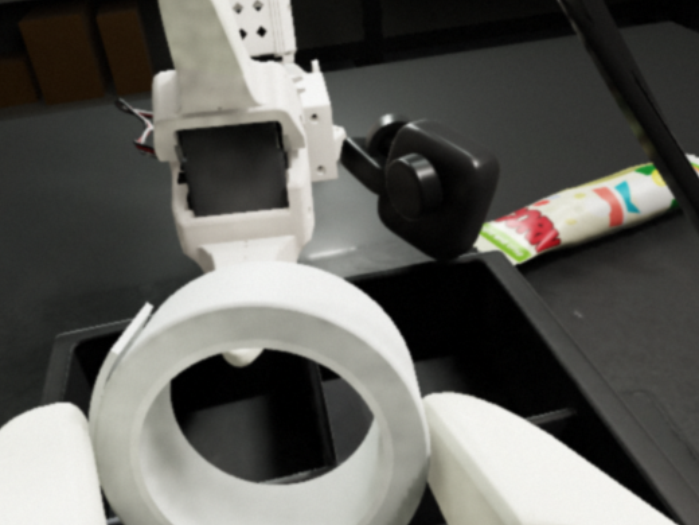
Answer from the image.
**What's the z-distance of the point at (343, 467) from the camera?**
Around 115 millimeters.

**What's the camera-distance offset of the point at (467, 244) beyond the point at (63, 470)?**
Around 168 millimeters.

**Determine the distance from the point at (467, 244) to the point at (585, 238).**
Around 117 millimeters.

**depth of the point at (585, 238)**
Around 338 millimeters.

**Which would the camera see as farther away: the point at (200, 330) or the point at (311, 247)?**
The point at (311, 247).

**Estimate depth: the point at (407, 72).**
Around 612 millimeters.

